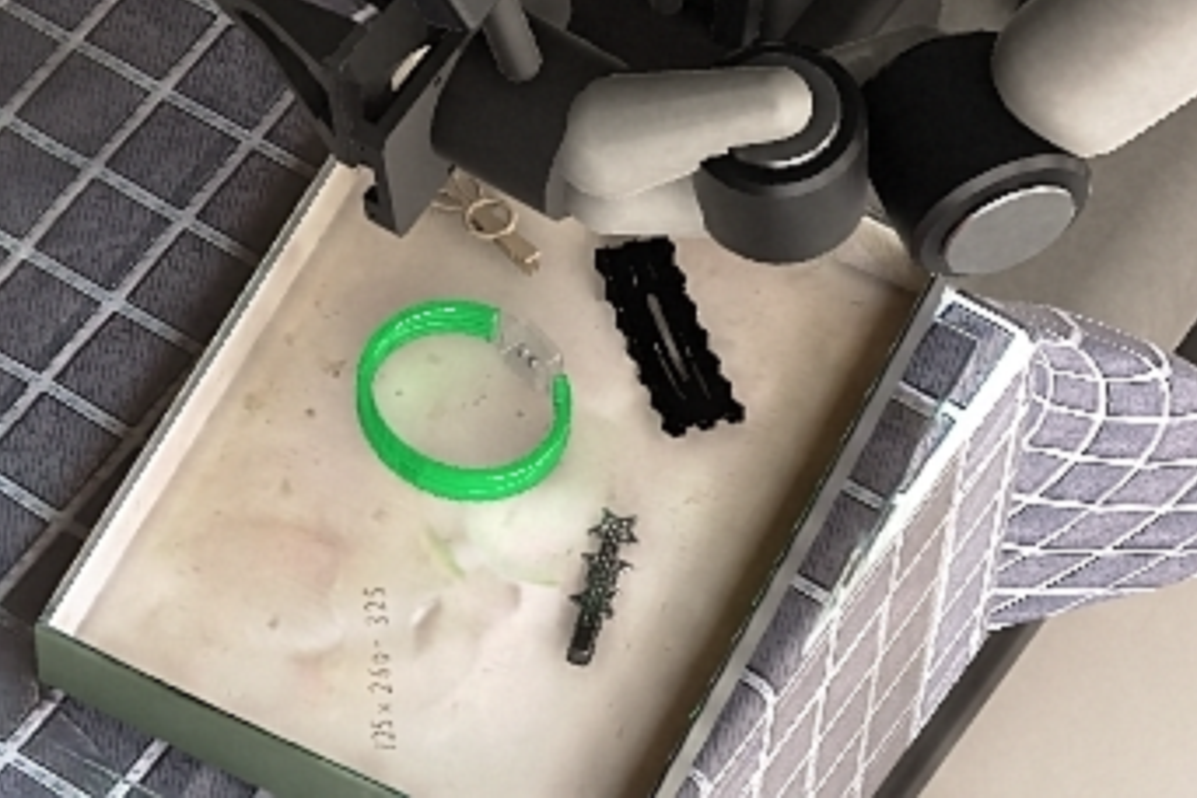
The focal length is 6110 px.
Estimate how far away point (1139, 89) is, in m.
1.919
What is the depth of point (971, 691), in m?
2.665
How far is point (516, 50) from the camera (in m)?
1.965
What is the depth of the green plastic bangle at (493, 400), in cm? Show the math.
Real span ≈ 7.4 cm
Endpoints: (357, 400), (569, 400)
Span in the image = 569 - 357 = 212 px
Depth = focal length * real span / span in the image = 6110 * 7.4 / 212 = 213.3 cm
